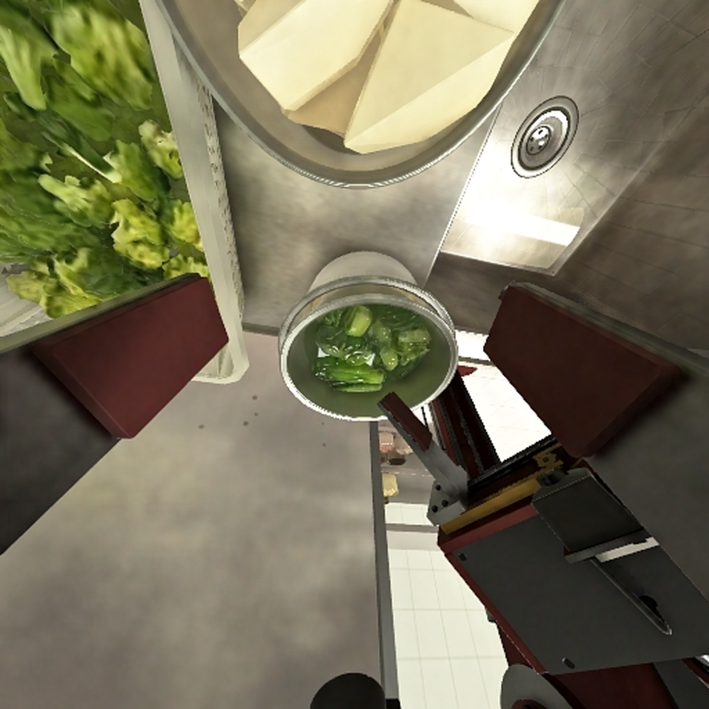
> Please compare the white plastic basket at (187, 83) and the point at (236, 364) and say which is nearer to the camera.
The white plastic basket at (187, 83) is nearer the lens.
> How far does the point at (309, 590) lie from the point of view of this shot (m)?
0.339 m from the camera.
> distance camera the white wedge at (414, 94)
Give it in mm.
Looks like 99 mm.
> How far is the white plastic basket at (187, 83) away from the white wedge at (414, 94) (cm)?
11.1 cm
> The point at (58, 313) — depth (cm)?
About 23.8 cm.
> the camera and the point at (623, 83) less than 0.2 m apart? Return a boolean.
False
